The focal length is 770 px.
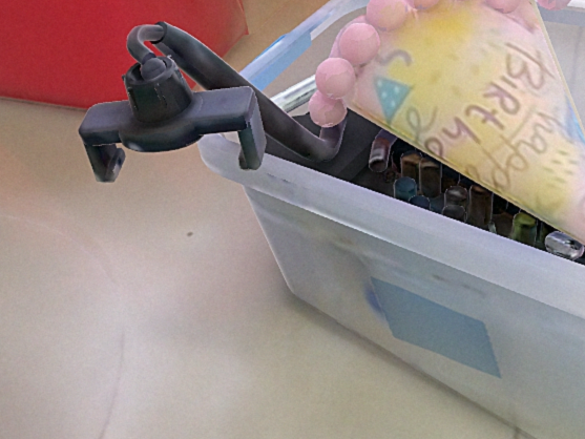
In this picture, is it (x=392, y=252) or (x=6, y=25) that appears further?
(x=6, y=25)

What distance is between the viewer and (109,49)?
2.219 ft

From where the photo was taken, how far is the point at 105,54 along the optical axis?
0.683 meters

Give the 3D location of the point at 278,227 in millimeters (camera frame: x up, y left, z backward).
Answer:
(-5, 9, -488)

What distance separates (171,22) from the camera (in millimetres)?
692

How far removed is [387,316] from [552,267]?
0.555ft

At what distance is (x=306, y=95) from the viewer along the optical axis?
510 millimetres

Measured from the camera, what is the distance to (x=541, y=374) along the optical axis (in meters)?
0.405

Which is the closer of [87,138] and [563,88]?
[87,138]

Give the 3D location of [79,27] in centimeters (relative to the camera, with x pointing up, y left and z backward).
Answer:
(16.5, 18.4, -66.7)

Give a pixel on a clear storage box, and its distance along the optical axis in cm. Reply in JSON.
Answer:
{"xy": [519, 307], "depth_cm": 37.5}

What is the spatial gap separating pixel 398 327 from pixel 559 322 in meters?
0.132

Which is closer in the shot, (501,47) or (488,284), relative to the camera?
(488,284)

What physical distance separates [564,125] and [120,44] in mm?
402

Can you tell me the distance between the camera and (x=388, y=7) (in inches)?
15.77

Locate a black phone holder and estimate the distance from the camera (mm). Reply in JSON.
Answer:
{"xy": [175, 109], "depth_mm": 324}

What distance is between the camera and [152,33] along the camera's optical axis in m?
0.350

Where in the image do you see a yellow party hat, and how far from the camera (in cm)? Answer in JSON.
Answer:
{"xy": [482, 75], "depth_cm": 40.9}

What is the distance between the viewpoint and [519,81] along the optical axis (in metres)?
0.412

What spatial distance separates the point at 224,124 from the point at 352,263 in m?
0.167
